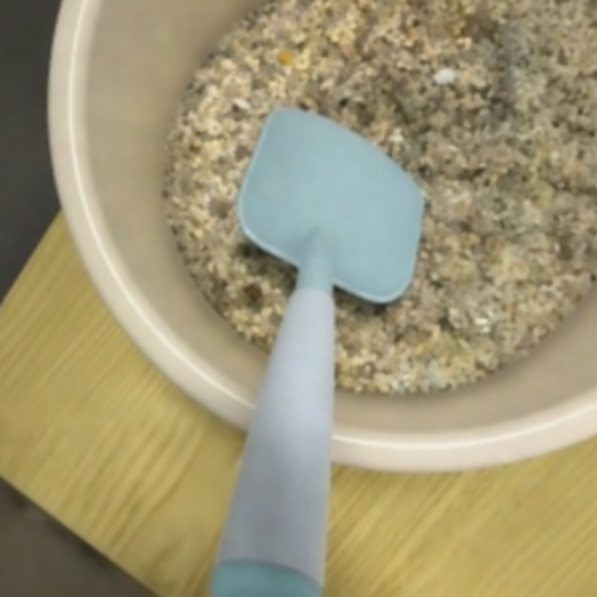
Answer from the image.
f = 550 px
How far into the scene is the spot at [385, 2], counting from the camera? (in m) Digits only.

0.242

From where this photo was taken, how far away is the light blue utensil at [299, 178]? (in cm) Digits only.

22.8

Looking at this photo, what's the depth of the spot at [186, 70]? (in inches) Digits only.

9.8

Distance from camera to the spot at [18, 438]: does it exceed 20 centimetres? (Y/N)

Y.

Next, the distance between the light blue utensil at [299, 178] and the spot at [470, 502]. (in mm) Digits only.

229

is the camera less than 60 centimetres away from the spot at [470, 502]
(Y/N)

Y.

